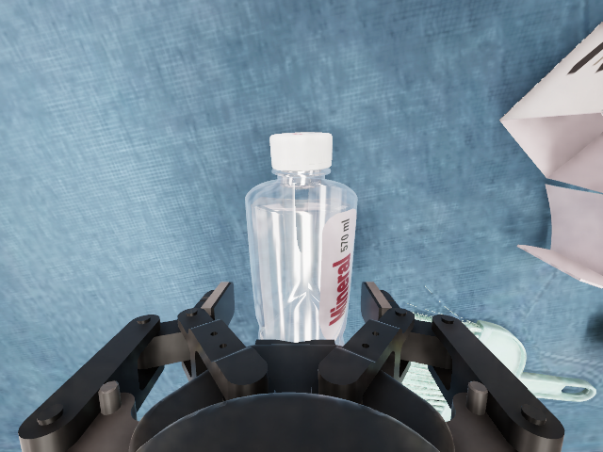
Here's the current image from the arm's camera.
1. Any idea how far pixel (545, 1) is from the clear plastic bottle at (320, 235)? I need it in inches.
Somewhere around 7in.
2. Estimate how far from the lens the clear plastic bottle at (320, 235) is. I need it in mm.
128mm from the camera.
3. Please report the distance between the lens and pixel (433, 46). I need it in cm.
15cm or so.
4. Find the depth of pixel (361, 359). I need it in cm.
That's 8cm.
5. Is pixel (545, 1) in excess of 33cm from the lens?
No
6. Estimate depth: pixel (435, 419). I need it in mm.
Somewhere near 70mm.
